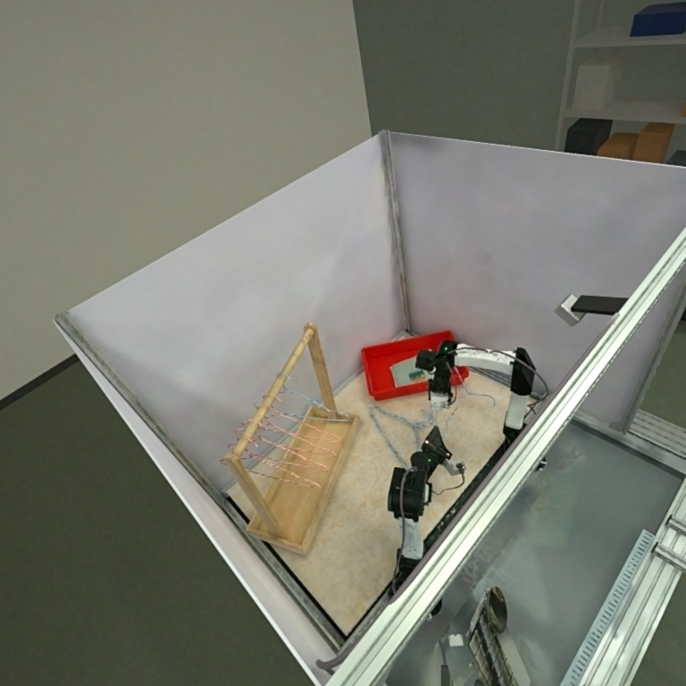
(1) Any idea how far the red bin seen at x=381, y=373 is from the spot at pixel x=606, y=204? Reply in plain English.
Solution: Estimated: 1.13 m.
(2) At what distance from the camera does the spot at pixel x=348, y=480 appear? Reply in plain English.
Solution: Depth: 1.65 m.
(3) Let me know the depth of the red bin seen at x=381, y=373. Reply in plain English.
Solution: Somewhere near 2.00 m.
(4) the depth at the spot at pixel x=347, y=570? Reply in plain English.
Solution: 1.41 m.
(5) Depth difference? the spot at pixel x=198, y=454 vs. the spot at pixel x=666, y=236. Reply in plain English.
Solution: 0.47 m behind.
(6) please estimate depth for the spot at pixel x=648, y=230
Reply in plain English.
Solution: 1.12 m, roughly.
